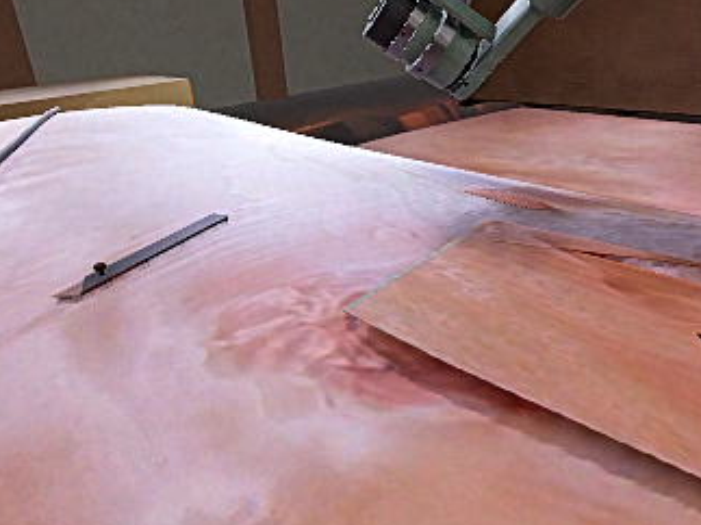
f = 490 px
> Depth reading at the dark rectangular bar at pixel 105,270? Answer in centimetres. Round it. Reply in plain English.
About 39 cm from the camera.
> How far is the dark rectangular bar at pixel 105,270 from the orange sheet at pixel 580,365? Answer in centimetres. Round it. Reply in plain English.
They're about 34 cm apart.
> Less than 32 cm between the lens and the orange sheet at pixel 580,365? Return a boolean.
true
